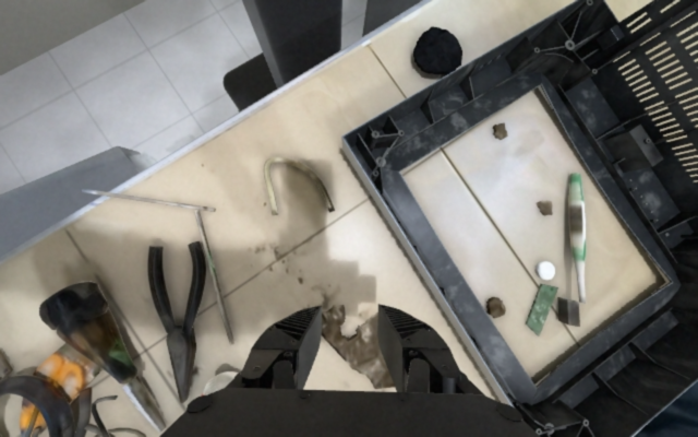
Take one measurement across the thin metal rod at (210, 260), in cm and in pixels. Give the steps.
True span ≈ 14.9 cm
Edge pixels: (197, 209), (232, 345)
Span in the image = √((232 - 197)² + (345 - 209)²) = 140 px
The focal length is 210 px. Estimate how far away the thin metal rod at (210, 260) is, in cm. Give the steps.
Distance = focal length · true span / span in the image = 210 · 14.9 / 140 = 22.4 cm
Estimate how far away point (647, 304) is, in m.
0.253
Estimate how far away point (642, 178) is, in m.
0.270
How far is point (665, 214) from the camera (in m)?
0.269
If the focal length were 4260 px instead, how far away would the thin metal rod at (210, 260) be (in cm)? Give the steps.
Distance = focal length · true span / span in the image = 4260 · 14.9 / 140 = 453.4 cm
